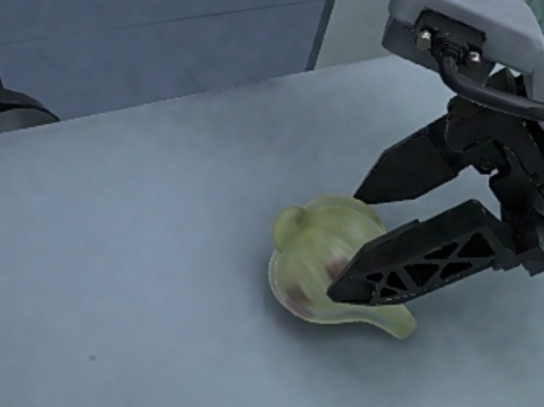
The real-world distance between the surface at 529,33 and the surface at 529,157 is approximately 1.8 inches.
Between the surface at 341,315 and the surface at 478,266, the lens is nearest to the surface at 478,266.
From where the picture was taken, the surface at 529,157 is about 10.5 inches away.
The distance from the camera to the surface at 274,234 is 13.4 inches.
The scene depth at the surface at 529,33 is 9.8 inches.
As far as I can tell, the surface at 430,249 is 10.4 inches from the camera.
Relative to the camera, the surface at 352,294 sits at a depth of 11.8 inches.
